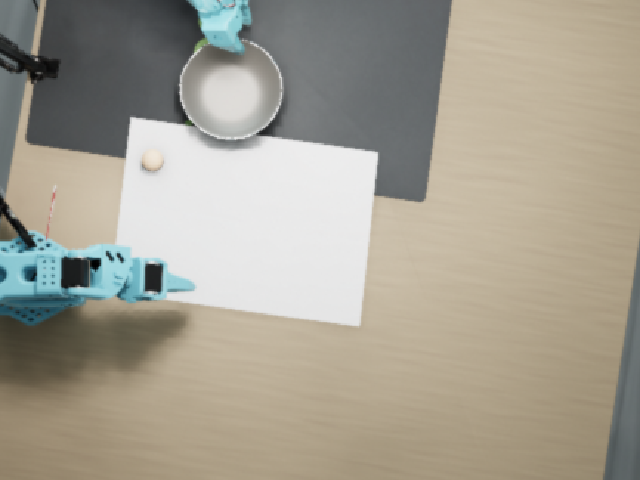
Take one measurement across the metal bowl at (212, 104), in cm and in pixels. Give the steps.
Physical size ≈ 12.1 cm
Edge pixels: (180, 97), (282, 82)
Size in the image = √((282 − 180)² + (97 − 82)²) = 103 px
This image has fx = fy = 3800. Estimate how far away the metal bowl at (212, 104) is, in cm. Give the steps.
Depth = focal length × physical size / size in the image = 3800 × 12.1 / 103 = 446.4 cm
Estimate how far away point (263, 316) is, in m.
4.482
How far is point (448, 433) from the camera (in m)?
4.471
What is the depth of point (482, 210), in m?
4.512
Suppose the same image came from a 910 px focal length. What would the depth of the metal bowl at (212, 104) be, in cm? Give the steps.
Depth = focal length × physical size / size in the image = 910 × 12.1 / 103 = 106.9 cm
